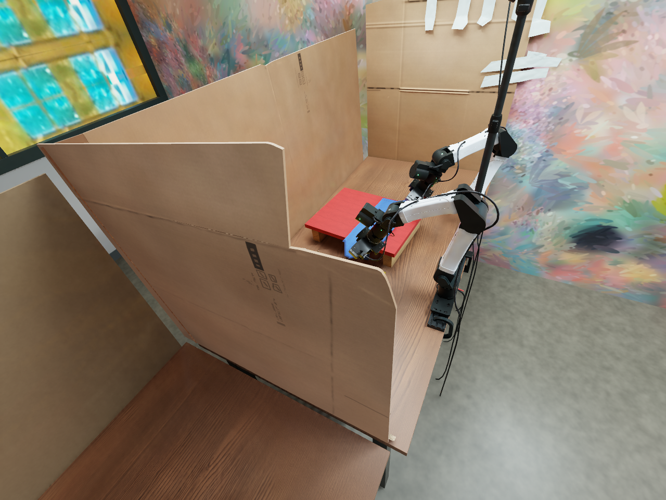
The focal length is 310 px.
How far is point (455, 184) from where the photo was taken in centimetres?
179.1

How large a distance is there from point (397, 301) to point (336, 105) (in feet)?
3.596

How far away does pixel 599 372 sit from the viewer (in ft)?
5.410

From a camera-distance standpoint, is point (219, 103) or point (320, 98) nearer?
point (219, 103)

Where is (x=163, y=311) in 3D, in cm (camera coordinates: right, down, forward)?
(-123.3, 44.5, 226.3)

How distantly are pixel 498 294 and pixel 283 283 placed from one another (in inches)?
76.84

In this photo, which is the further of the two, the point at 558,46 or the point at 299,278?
the point at 558,46

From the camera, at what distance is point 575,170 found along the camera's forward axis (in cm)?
165.9

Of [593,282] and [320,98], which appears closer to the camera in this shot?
[320,98]

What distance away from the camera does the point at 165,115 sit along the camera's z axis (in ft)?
2.866

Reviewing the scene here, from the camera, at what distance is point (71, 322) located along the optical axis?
83.2 cm

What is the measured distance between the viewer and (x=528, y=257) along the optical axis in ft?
6.911

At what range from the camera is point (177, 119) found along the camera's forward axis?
906mm

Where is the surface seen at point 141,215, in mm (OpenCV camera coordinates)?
(-407, -72, 660)

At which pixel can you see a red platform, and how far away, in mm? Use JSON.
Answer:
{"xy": [342, 219], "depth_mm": 1468}

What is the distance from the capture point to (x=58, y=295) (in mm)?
790

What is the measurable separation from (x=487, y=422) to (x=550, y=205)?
1.261 meters

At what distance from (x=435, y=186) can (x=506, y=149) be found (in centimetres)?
58.2
